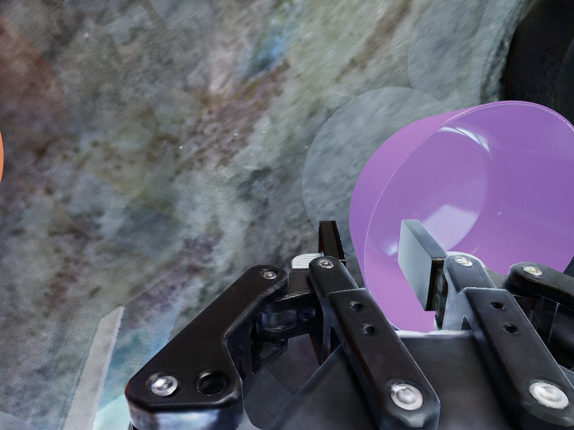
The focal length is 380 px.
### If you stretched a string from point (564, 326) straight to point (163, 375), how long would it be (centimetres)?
about 11.3 centimetres

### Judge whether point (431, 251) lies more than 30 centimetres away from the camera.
no

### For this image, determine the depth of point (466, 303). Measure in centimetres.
about 9.9 centimetres

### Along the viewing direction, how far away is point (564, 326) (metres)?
about 0.114 metres

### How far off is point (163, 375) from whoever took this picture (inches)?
about 3.2 inches

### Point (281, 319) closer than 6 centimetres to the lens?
no

